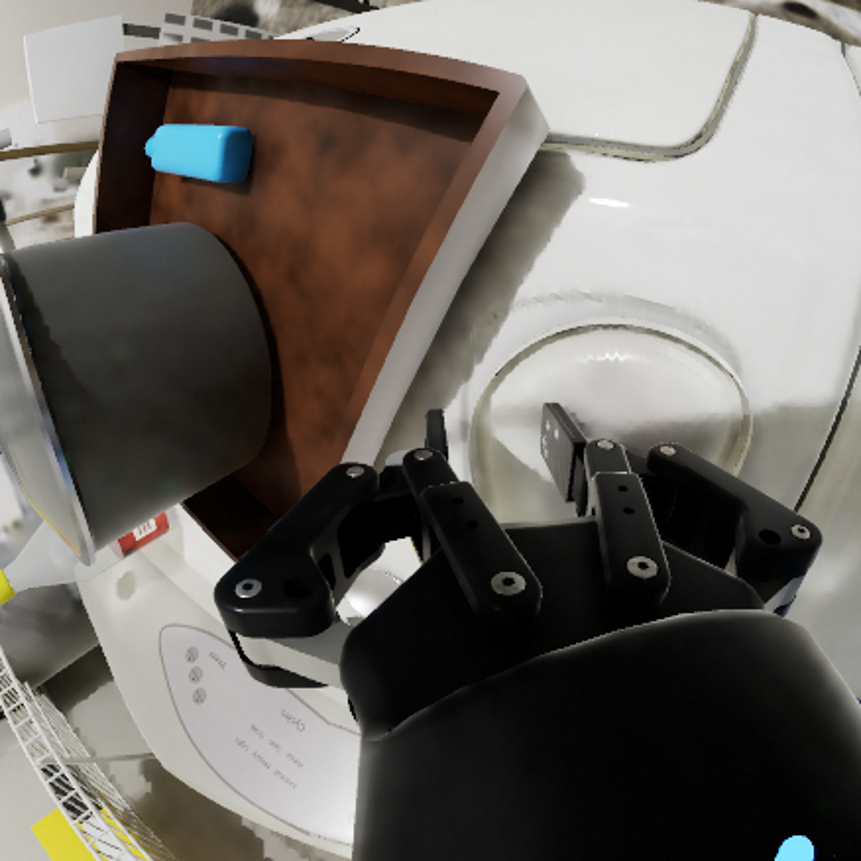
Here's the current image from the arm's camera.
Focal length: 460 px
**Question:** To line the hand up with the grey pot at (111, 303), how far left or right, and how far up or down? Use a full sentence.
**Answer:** The lateral and vertical move bringing the gripper in line with the grey pot at (111, 303) is 17.0 cm left and 5.2 cm up.

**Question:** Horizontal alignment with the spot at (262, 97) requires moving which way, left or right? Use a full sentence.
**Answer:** To bring the tool in line with the spot at (262, 97), nudge it left.

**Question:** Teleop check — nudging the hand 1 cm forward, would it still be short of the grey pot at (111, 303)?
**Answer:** yep

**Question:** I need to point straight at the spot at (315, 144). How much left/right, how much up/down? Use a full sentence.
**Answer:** In the plane normal to the approach direction, the tool must move to align with the spot at (315, 144) by 7.8 cm left and 11.8 cm up.

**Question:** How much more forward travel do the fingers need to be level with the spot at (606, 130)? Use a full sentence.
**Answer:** The forward offset of the spot at (606, 130) from the gripper's fingertips along the gripper's pointing direction is 1.7 cm.

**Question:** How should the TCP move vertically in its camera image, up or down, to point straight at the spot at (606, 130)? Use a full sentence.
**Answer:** To point right at the spot at (606, 130), the image-frame shift for the gripper is up.

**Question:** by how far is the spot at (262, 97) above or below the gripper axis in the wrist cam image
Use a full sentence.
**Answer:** In the gripper's own frame, the spot at (262, 97)'s up/down displacement from the approach line is 15.5 cm up.

